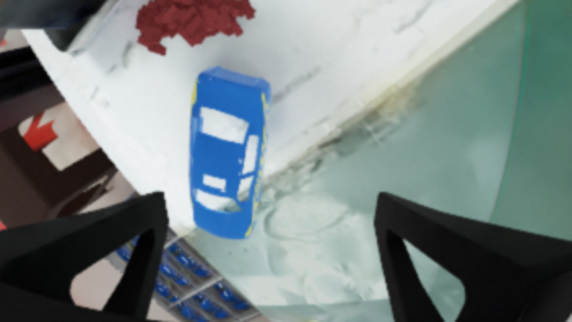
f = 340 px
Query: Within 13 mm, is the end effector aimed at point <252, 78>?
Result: no
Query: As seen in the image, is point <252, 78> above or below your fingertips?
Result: above
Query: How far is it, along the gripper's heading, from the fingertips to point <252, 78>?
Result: roughly 111 mm
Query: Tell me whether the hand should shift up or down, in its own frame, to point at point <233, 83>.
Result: up
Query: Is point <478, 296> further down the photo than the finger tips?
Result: yes
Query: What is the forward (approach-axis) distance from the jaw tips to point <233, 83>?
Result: roughly 95 mm
